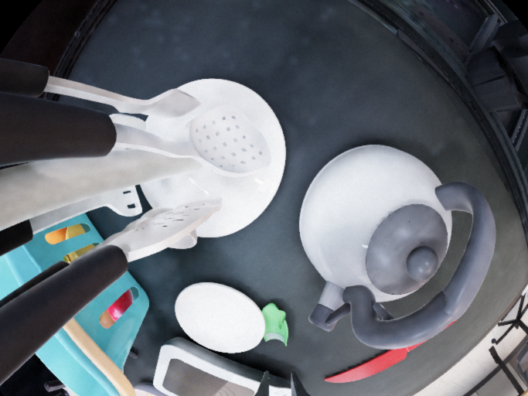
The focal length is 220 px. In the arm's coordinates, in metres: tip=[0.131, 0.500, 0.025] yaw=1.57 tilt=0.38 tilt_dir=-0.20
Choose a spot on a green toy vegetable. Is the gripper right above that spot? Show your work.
Green toy vegetable: at (274, 329)
Spot straight below the gripper: (283, 321)
Offset right in the image ≈ -0.009 m
Offset up in the image ≈ -0.020 m
Image right, in the arm's axes = (cos(yaw), sin(yaw)) = (cos(1.57), sin(1.57)) = (0.001, 1.000)
Image up, in the arm's axes = (-sin(yaw), cos(yaw)) = (-1.000, 0.001)
Move = offset right · image right + offset up · image up = -0.009 · (0.001, 1.000) + (-0.020) · (-1.000, 0.001) = (0.020, -0.009) m
New position = tip + move = (0.131, 0.500) + (0.020, -0.009) = (0.151, 0.491) m
Length of the move = √(0.020² + (-0.009)²) = 0.022 m
Lined up (within 0.02 m)? 0.022 ≥ 0.02, so no
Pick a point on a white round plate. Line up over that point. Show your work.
White round plate: at (209, 318)
Spot straight below the gripper: (283, 321)
Offset right in the image ≈ -0.081 m
Offset up in the image ≈ -0.011 m
Image right, in the arm's axes = (cos(yaw), sin(yaw)) = (cos(1.57), sin(1.57)) = (0.001, 1.000)
Image up, in the arm's axes = (-sin(yaw), cos(yaw)) = (-1.000, 0.001)
Move = offset right · image right + offset up · image up = -0.081 · (0.001, 1.000) + (-0.011) · (-1.000, 0.001) = (0.011, -0.081) m
New position = tip + move = (0.131, 0.500) + (0.011, -0.081) = (0.142, 0.419) m
Length of the move = √(0.011² + (-0.081)²) = 0.082 m
Lined up already (within 0.02 m)? 0.082 ≥ 0.02, so no
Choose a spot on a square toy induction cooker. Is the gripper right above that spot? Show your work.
Square toy induction cooker: at (207, 370)
Spot straight below the gripper: (283, 321)
Offset right in the image ≈ -0.085 m
Offset up in the image ≈ -0.070 m
Image right, in the arm's axes = (cos(yaw), sin(yaw)) = (cos(1.57), sin(1.57)) = (0.001, 1.000)
Image up, in the arm's axes = (-sin(yaw), cos(yaw)) = (-1.000, 0.001)
Move = offset right · image right + offset up · image up = -0.085 · (0.001, 1.000) + (-0.070) · (-1.000, 0.001) = (0.070, -0.085) m
New position = tip + move = (0.131, 0.500) + (0.070, -0.085) = (0.201, 0.415) m
Length of the move = √(0.070² + (-0.085)²) = 0.110 m
Lined up (within 0.02 m)? 0.110 ≥ 0.02, so no
